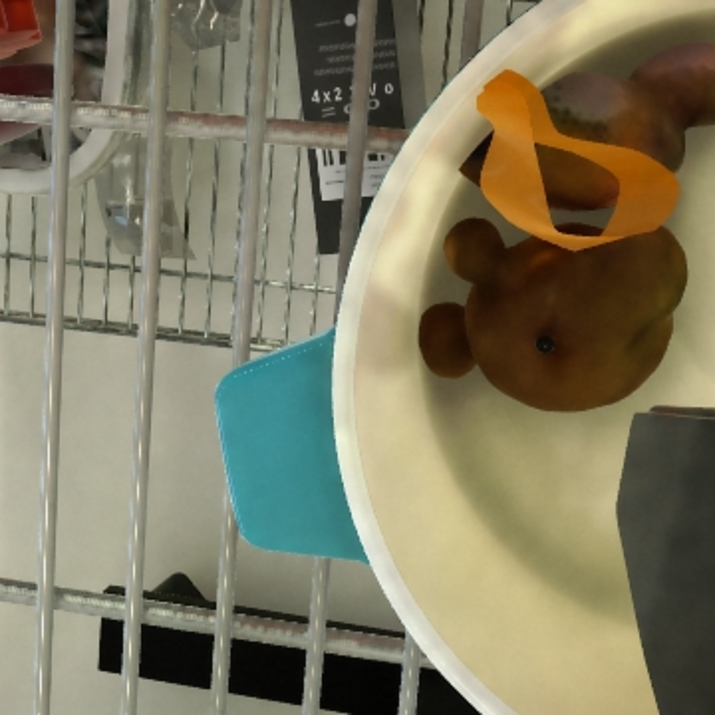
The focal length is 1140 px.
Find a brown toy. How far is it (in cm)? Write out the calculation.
Pixel: (590, 296)
Endpoints: (516, 400), (623, 79)
Size in the image = √((623 − 516)² + (400 − 79)²) = 338 px
True size ≈ 5.6 cm
Distance = focal length × true size / size in the image = 1140 × 5.6 / 338 = 18.9 cm
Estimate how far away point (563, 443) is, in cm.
21.7
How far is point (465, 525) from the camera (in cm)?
20.7
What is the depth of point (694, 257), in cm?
20.7
